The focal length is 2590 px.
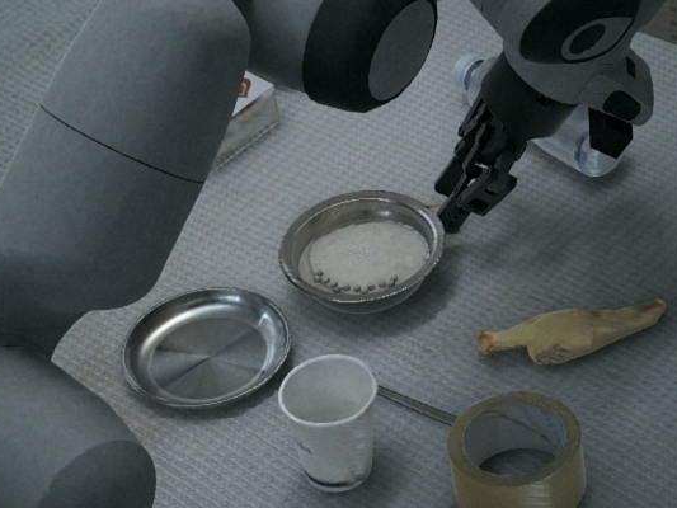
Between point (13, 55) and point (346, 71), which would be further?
point (13, 55)

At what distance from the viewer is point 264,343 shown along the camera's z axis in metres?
2.12

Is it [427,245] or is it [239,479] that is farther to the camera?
[427,245]

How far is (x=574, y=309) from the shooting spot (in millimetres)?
2062

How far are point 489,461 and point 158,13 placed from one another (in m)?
0.60

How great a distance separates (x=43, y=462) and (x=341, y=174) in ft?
2.69

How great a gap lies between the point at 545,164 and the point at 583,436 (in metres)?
0.33

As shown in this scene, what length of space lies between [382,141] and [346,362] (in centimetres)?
37.0

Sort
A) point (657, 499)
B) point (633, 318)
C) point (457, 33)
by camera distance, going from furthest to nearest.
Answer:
point (457, 33) > point (633, 318) > point (657, 499)

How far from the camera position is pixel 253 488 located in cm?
199.6

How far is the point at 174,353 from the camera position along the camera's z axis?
2.12m

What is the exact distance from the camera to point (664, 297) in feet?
6.87

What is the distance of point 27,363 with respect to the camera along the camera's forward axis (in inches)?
61.00

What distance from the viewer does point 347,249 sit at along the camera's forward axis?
7.065 feet

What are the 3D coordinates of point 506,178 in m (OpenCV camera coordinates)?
(0.134, -0.061, 2.075)

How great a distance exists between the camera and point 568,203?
2.20 metres

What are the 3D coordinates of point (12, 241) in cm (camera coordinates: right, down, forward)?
(-19.2, -0.7, 152.3)
